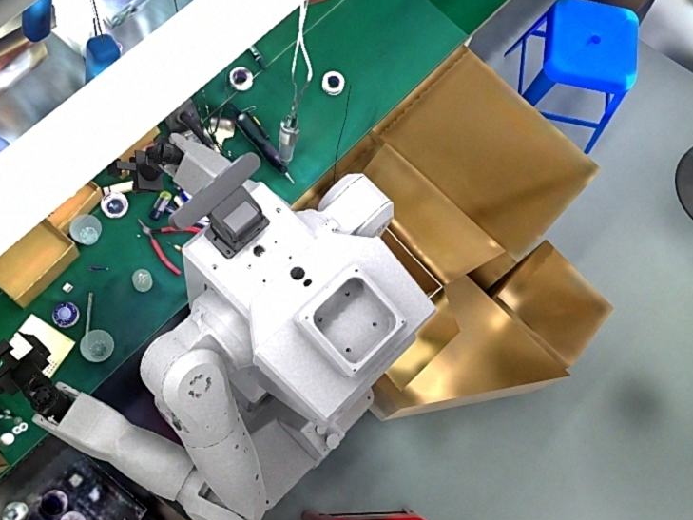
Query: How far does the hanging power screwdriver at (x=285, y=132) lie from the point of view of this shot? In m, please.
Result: 2.02
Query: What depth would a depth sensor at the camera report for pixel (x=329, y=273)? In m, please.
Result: 1.36
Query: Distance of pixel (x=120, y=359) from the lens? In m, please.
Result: 2.08
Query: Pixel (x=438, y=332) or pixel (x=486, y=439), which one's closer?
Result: pixel (x=438, y=332)
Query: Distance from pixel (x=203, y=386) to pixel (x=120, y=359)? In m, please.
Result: 0.70
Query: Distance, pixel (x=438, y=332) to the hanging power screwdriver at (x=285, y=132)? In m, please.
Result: 0.80
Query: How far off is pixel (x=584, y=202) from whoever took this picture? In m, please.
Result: 3.30
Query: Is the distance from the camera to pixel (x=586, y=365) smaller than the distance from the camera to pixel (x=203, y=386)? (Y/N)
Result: N
